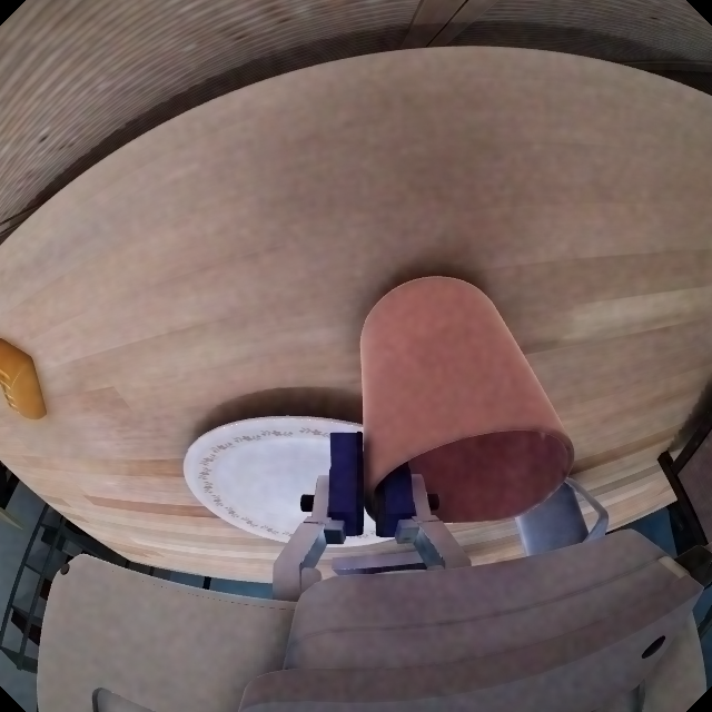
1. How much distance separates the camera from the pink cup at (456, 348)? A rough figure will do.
11 centimetres.
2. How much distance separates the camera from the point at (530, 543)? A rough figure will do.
29 centimetres.
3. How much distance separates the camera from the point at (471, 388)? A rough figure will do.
10 centimetres.
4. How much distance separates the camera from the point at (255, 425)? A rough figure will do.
22 centimetres.
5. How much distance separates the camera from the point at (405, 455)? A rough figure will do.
9 centimetres.
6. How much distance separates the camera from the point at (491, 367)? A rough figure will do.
10 centimetres.
